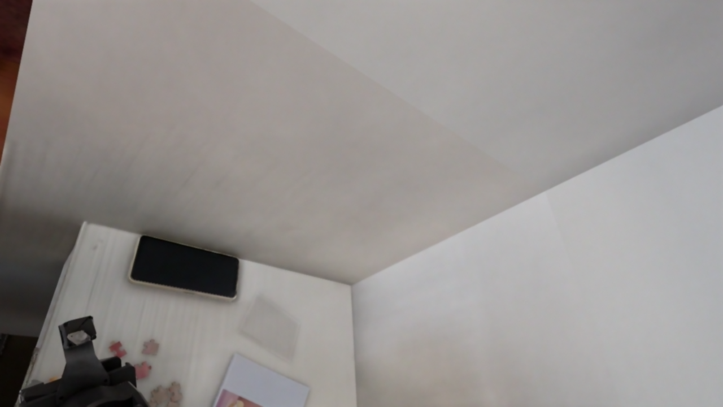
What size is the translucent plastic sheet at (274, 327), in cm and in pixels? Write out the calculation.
Physical size ≈ 10.3 cm
Edges: (247, 312), (295, 340)
Size in pixels = √((295 - 247)² + (340 - 312)²) = 56 px
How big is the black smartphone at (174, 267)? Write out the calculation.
Physical size ≈ 16.6 cm
Edges: (132, 257), (237, 283)
Size in pixels = √((237 - 132)² + (283 - 257)²) = 108 px
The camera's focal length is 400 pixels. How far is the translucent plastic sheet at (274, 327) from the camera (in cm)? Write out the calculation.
Distance from the camera = focal length × physical size / size in pixels = 400 × 10.3 / 56 = 73.6 cm
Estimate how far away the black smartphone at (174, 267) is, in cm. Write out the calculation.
Distance from the camera = focal length × physical size / size in pixels = 400 × 16.6 / 108 = 61.5 cm
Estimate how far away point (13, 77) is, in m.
1.281
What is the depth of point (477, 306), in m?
0.632
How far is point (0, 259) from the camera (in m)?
0.673
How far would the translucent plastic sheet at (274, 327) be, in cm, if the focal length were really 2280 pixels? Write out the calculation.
Distance from the camera = focal length × physical size / size in pixels = 2280 × 10.3 / 56 = 419.4 cm
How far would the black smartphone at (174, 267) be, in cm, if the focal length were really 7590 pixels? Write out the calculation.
Distance from the camera = focal length × physical size / size in pixels = 7590 × 16.6 / 108 = 1166.6 cm
